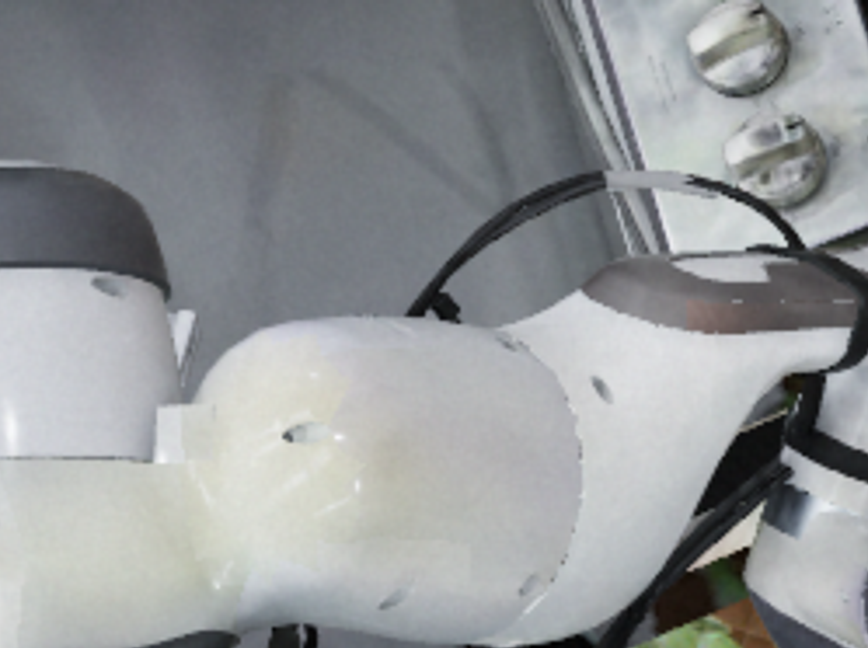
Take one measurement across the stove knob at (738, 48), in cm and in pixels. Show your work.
Physical span ≈ 5.3 cm
Endpoints: (704, 83), (773, 14)
Apparent span = √((773 − 704)² + (83 − 14)²) = 98 px
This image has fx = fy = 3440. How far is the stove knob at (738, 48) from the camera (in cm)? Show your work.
Depth = focal length × physical span / apparent span = 3440 × 5.3 / 98 = 186.0 cm
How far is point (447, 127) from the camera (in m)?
2.818
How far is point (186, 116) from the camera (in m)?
2.818
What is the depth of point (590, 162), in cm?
269.9
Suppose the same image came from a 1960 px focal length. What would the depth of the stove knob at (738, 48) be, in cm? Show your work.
Depth = focal length × physical span / apparent span = 1960 × 5.3 / 98 = 106.0 cm
